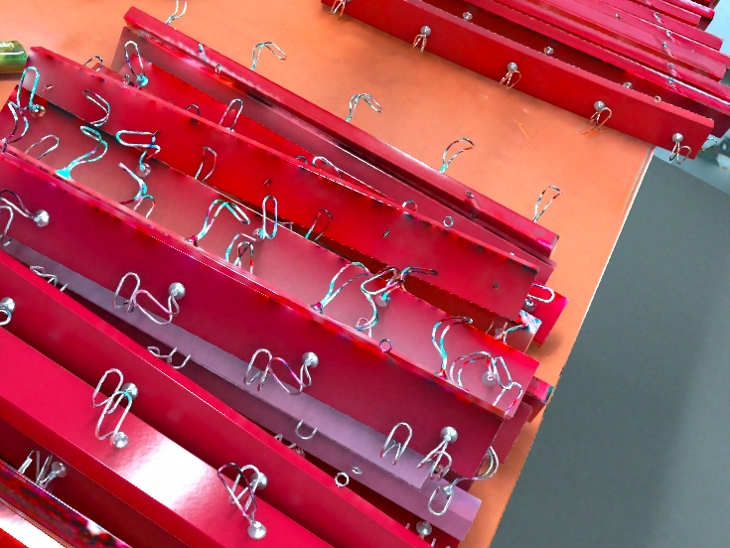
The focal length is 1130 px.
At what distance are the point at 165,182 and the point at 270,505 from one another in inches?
10.26

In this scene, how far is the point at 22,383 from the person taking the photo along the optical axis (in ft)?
2.007

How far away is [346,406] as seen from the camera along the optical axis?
0.654 m

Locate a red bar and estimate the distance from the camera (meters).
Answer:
[570,80], 1.108 meters

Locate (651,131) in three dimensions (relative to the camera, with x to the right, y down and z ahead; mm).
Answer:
(283, -141, 1117)

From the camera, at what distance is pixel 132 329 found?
2.308 feet

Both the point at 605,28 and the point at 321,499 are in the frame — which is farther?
the point at 605,28

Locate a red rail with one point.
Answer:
(427, 178)

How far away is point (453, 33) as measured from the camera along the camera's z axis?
1113mm

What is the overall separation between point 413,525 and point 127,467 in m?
0.190

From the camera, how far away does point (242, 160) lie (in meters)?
0.815

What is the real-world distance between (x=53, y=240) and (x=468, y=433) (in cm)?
26.8

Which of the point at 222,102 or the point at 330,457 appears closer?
the point at 330,457

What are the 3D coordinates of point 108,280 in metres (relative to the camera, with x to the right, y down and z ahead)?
(-0.151, 0.004, 0.667)

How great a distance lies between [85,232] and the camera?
665 mm

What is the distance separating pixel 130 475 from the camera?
0.588 meters

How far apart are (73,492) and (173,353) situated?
106 millimetres

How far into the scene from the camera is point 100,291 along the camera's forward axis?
2.292ft

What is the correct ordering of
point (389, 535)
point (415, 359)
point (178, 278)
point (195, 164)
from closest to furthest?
point (389, 535) < point (178, 278) < point (415, 359) < point (195, 164)
